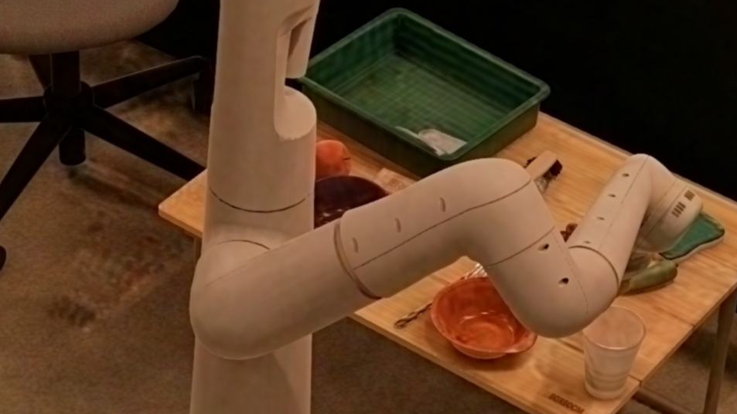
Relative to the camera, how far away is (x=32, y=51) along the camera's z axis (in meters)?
4.289

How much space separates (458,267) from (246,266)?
0.759m

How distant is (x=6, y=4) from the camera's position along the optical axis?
4315 millimetres

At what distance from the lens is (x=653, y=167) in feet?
11.258

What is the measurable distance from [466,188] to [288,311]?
0.957 ft

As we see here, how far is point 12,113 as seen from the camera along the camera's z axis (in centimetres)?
472.5

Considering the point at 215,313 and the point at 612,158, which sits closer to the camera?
the point at 215,313

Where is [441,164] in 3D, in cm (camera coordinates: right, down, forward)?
(11.4, -6.7, 407.2)

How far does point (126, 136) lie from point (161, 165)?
8.4 centimetres

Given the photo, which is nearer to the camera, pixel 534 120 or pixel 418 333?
pixel 418 333

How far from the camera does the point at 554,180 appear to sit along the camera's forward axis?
13.595 feet

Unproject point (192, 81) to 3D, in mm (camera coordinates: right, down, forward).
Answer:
(-331, -237, 4945)

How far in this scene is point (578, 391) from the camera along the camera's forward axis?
3769 millimetres

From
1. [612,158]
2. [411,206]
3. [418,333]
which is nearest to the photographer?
[411,206]

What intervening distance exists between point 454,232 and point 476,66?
1.206 meters

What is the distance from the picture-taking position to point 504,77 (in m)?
4.250

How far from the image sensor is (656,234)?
3.444m
